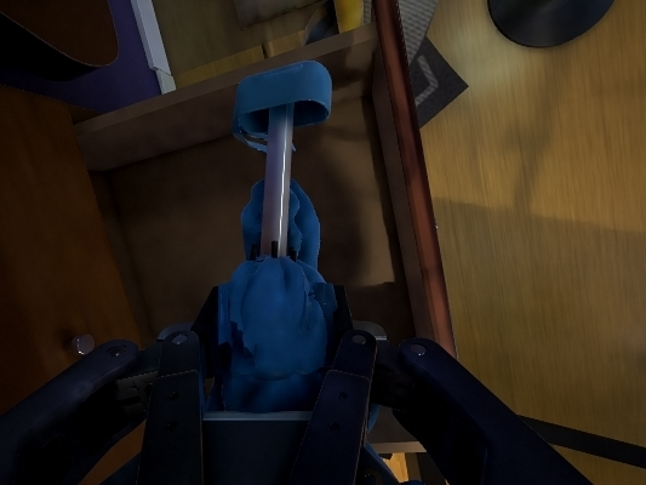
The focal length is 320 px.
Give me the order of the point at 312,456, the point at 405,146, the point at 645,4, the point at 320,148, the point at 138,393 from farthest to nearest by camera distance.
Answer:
the point at 645,4 > the point at 320,148 > the point at 405,146 > the point at 138,393 > the point at 312,456

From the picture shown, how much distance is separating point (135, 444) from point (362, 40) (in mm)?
348

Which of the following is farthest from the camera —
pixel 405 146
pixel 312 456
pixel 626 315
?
pixel 626 315

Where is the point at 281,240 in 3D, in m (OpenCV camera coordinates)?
(-0.018, -0.001, 0.136)

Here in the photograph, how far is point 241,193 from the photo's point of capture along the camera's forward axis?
15.62 inches

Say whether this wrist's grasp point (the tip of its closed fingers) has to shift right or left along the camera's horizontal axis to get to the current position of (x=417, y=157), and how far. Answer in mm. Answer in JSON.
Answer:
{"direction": "right", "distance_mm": 85}

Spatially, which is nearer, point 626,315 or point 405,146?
point 405,146

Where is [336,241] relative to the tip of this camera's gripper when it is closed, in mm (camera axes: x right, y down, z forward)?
(37, -30, 237)

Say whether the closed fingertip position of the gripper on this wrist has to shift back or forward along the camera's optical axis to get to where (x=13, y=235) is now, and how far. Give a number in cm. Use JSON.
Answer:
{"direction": "forward", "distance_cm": 3.1}

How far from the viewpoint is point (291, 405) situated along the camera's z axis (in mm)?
105

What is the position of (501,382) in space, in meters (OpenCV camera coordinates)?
(0.662, 0.525, 1.248)

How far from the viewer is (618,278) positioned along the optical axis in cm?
113.7

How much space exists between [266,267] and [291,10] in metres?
1.27

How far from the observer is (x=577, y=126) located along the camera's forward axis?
3.512 ft

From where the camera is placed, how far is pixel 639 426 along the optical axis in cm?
121.7

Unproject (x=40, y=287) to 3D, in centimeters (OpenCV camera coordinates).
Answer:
(-18.4, 3.0, 19.6)

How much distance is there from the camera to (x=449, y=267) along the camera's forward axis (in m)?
1.19

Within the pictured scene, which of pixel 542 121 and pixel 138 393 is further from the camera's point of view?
pixel 542 121

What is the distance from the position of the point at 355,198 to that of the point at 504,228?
966 mm

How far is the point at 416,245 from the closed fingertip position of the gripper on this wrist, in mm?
122

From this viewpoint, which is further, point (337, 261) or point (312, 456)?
point (337, 261)

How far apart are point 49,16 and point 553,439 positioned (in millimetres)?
1717

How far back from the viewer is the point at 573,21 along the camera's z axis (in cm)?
99.6

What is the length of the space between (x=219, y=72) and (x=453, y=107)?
837 millimetres

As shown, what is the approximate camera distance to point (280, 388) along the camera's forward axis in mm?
106

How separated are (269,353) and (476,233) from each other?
119.4 cm

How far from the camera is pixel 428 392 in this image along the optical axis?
4.08 inches
